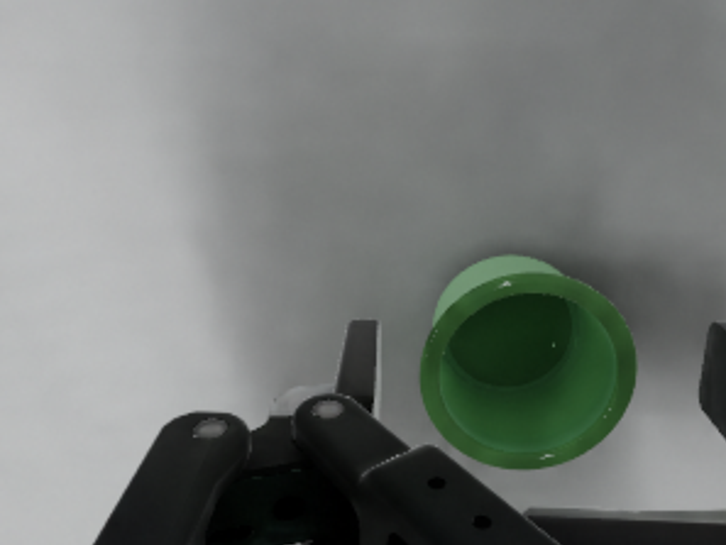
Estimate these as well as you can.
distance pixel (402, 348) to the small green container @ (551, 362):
45 millimeters
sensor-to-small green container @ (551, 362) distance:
210 millimeters
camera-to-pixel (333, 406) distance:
116 millimeters
